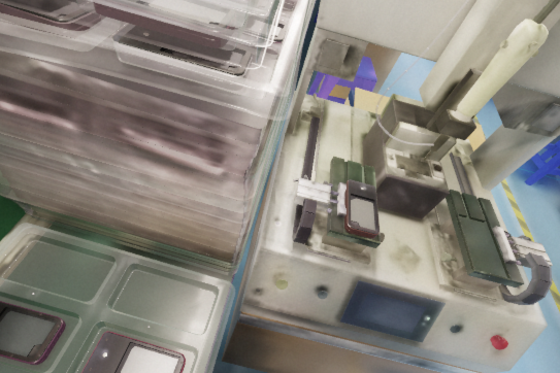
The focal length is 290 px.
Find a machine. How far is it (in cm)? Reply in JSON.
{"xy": [497, 253], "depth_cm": 49.8}
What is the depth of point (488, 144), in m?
0.734
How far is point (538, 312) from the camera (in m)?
0.525
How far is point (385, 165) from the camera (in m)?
0.558
